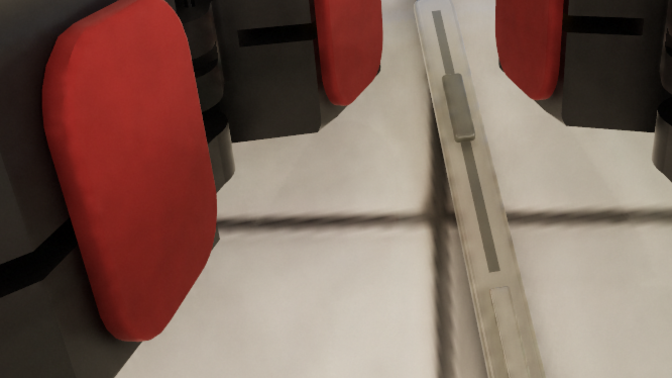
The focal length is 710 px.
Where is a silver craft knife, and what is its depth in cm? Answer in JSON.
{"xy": [435, 25], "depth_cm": 19.0}
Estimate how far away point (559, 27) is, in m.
0.124
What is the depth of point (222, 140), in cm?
11.6
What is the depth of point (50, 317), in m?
0.063
